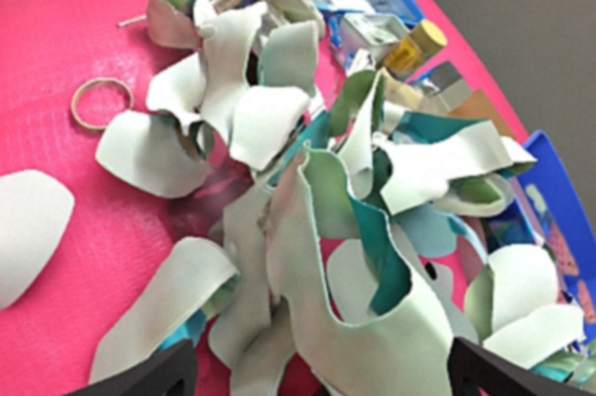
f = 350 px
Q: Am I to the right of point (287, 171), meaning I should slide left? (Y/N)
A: Y
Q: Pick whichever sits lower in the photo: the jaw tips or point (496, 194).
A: the jaw tips
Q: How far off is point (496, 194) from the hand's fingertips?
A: 399 mm
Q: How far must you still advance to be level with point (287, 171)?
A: 211 mm
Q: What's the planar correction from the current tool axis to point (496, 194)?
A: right by 236 mm; down by 34 mm
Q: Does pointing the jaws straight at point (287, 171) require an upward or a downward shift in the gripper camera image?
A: up
